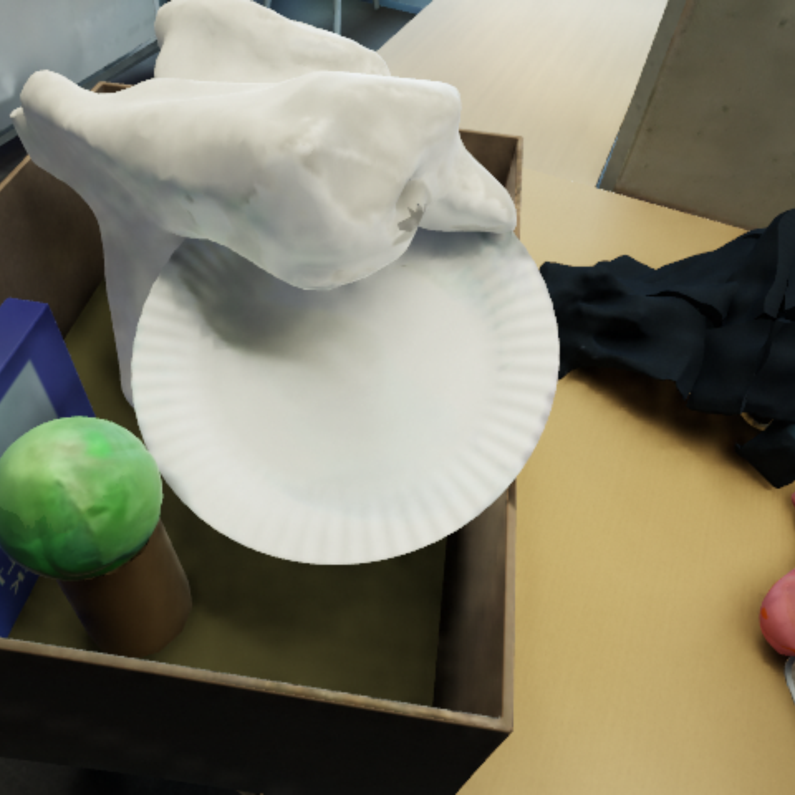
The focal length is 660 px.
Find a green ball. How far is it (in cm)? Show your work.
Location: (68, 510)
Opposite edges: (74, 417), (74, 581)
Size in pixels = 581 - 417 = 164 px
Real size ≈ 7.7 cm
Distance from the camera = focal length * real size / size in pixels = 660 * 7.7 / 164 = 31.0 cm
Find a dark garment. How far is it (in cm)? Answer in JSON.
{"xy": [717, 313], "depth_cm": 65.1}
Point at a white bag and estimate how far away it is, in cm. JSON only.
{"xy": [345, 133], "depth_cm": 28.0}
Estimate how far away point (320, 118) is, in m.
0.271
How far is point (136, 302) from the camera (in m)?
0.453
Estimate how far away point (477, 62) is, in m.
1.272
